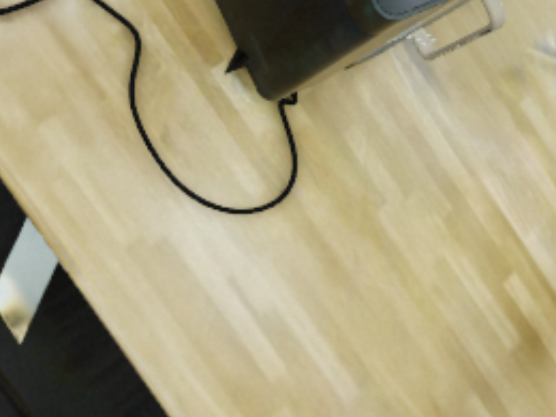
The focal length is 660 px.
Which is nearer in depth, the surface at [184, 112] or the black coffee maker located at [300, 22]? the black coffee maker located at [300, 22]
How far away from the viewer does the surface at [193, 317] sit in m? approx. 0.813 m
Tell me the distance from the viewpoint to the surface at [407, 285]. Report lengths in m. approx. 0.928 m
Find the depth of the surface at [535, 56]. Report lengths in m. approx. 1.048 m
